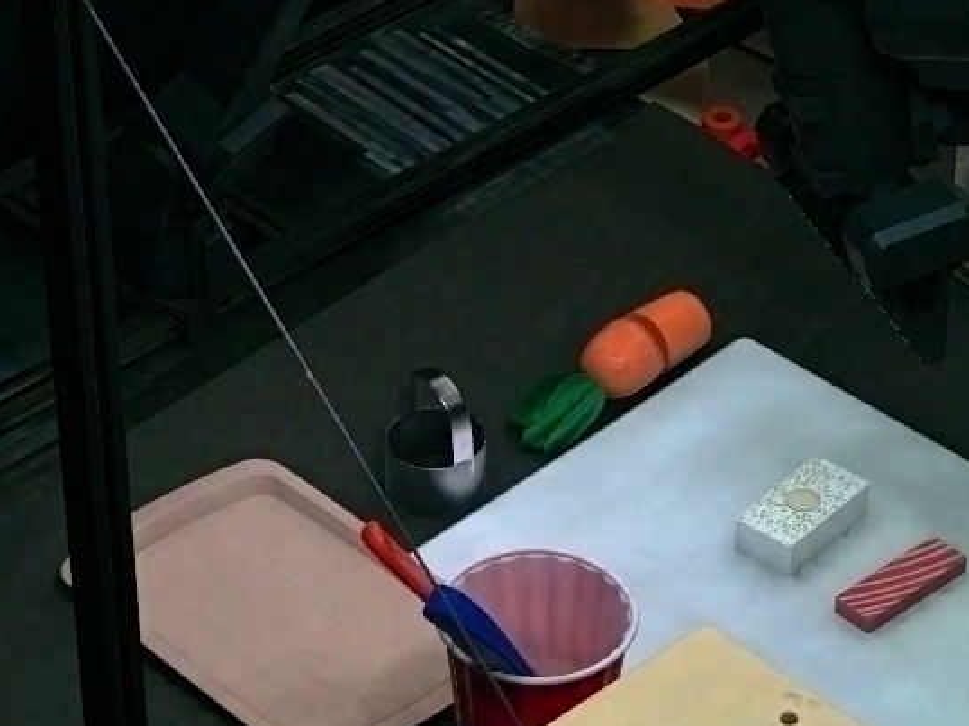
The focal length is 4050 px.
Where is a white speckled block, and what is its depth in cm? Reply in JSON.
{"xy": [825, 507], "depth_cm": 214.3}
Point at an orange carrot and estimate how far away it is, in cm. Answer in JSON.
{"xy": [631, 357], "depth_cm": 224.4}
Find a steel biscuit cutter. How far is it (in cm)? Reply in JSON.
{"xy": [452, 485], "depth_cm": 218.0}
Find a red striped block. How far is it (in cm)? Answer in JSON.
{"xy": [878, 609], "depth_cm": 209.7}
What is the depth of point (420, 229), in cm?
240.3
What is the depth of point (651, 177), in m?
2.436
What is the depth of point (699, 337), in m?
2.279
